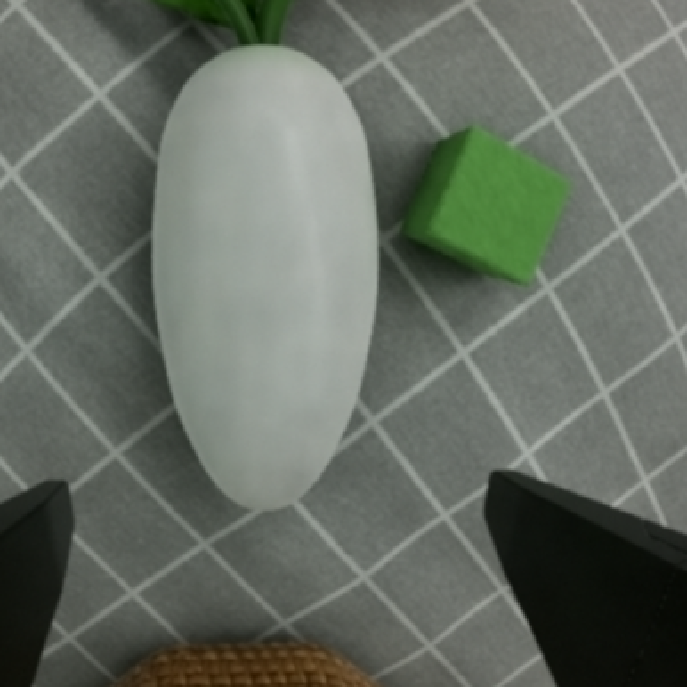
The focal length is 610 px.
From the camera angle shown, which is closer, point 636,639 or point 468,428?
point 636,639

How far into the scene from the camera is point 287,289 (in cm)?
13.5

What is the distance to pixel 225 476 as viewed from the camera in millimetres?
154

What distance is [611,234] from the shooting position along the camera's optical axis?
0.678ft

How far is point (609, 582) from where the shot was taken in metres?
0.078

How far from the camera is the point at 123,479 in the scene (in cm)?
19.6

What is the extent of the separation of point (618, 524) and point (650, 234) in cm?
16.2

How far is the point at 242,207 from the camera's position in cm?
13.1

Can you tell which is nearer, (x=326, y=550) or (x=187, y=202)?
(x=187, y=202)

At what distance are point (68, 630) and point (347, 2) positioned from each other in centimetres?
25.5

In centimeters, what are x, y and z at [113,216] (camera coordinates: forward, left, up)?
(17.9, 7.1, 4.2)

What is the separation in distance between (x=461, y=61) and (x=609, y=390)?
0.129 meters

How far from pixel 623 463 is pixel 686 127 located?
0.136 metres

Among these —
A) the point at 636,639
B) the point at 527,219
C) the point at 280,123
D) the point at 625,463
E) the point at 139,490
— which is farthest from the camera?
the point at 625,463

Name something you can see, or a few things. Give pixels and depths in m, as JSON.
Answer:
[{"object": "white radish", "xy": [250, 113], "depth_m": 0.130}, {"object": "green cube block", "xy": [495, 205], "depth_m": 0.163}]

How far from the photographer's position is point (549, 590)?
0.091m

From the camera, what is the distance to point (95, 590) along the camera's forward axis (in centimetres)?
20.4

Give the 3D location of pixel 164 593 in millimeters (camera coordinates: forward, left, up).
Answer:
(209, 67, -95)
